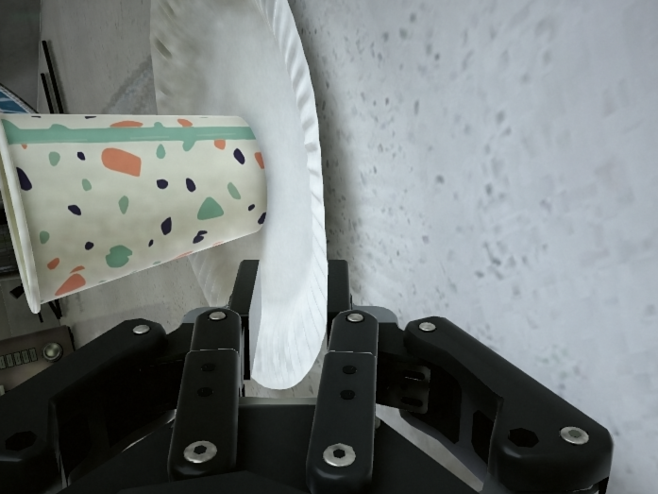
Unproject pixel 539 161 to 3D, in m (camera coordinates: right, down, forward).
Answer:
(0.052, -0.021, 0.169)

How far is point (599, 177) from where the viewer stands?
0.153m

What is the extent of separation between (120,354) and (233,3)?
0.202 meters

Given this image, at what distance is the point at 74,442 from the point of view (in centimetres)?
15.8

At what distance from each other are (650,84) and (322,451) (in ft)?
0.318

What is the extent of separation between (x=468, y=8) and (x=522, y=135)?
0.038m

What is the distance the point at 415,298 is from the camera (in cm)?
23.0

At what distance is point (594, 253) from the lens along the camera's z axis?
0.159 metres

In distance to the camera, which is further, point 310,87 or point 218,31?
point 218,31

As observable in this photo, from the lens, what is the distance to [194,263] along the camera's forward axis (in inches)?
16.49

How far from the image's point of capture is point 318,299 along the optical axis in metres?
0.261

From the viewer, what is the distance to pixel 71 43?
2.354 feet

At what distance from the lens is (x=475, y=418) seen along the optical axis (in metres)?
0.155

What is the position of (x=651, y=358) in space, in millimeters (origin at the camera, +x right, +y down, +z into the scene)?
(71, 25, 151)

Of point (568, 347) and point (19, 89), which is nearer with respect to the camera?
point (568, 347)

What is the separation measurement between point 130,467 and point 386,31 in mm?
149

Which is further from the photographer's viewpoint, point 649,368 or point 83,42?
point 83,42

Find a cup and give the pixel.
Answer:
(146,182)
